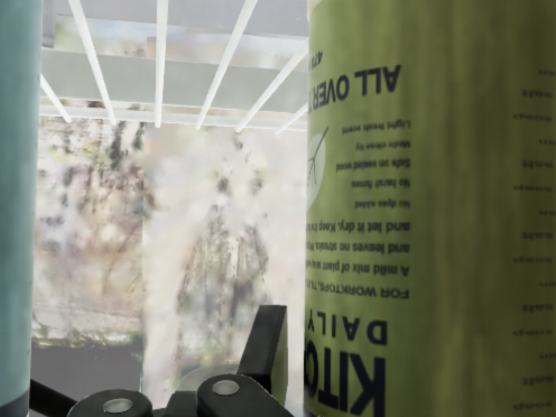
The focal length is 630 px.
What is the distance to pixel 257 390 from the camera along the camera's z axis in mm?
112

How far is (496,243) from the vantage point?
116mm

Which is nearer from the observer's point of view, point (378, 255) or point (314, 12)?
point (378, 255)

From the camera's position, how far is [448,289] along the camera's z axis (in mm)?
117

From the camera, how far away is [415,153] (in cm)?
12.0

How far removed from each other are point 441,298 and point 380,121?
0.121ft

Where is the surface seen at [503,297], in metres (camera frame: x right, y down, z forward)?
(0.043, 0.017, 0.116)

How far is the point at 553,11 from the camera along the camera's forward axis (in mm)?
121

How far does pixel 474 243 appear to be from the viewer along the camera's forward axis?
0.116m

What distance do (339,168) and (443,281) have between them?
0.032 meters

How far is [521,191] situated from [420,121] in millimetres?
23

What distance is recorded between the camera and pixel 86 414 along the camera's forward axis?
10.7 centimetres

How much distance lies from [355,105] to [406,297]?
0.132ft

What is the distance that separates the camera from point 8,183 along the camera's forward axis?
118 mm

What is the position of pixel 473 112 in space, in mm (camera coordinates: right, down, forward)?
(38, -18, 117)

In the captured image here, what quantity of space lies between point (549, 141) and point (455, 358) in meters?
0.046

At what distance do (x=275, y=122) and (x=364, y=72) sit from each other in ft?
0.904

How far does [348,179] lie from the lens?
129 millimetres

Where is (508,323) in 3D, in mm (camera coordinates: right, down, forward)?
(44, 22, 116)

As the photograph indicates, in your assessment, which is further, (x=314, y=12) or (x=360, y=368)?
(x=314, y=12)
